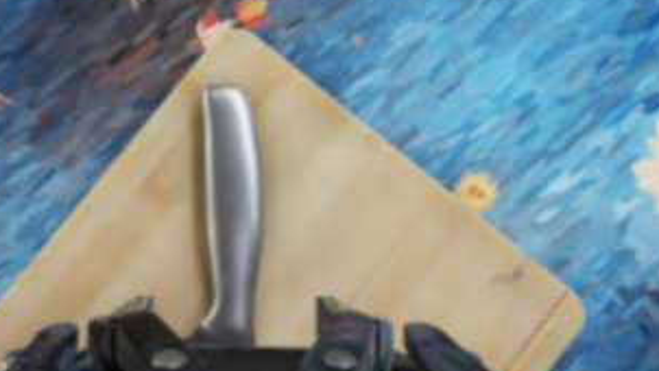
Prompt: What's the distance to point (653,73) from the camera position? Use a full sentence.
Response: The estimated depth of point (653,73) from the camera is 30.6 cm.

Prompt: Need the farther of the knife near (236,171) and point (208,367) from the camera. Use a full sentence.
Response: Between the knife near (236,171) and point (208,367), the more distant from the lens is the knife near (236,171).

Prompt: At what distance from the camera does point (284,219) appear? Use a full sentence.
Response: Point (284,219) is at a depth of 24.7 cm.

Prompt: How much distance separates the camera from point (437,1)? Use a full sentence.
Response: The distance between the lens and point (437,1) is 27.4 cm.

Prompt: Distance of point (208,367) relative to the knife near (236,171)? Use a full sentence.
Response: The distance from the knife near (236,171) to point (208,367) is 13.9 cm.

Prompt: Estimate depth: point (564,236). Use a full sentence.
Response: The camera is separated from point (564,236) by 30.2 cm.

